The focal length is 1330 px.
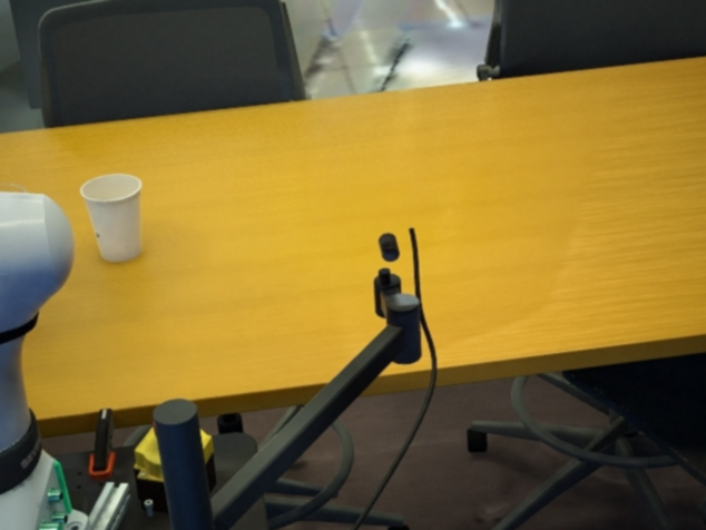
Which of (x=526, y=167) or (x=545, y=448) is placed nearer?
(x=526, y=167)

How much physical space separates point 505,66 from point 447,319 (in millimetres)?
940

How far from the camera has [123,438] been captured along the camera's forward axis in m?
3.25

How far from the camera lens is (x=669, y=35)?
258.6cm

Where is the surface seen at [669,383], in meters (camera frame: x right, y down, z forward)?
(0.482, 0.180, 2.019)

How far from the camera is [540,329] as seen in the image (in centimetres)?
172.6

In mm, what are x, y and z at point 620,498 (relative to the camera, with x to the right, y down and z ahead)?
(594, 518, 2945)

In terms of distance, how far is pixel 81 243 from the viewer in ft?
6.60

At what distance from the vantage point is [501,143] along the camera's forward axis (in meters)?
2.23

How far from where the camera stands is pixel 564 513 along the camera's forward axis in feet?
9.55

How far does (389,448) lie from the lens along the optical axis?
3154 mm

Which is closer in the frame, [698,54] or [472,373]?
[472,373]

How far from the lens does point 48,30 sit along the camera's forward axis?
7.954 feet

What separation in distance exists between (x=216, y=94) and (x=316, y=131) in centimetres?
27.5

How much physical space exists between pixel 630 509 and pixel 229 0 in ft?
4.58

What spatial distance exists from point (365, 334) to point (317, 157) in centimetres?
56.3
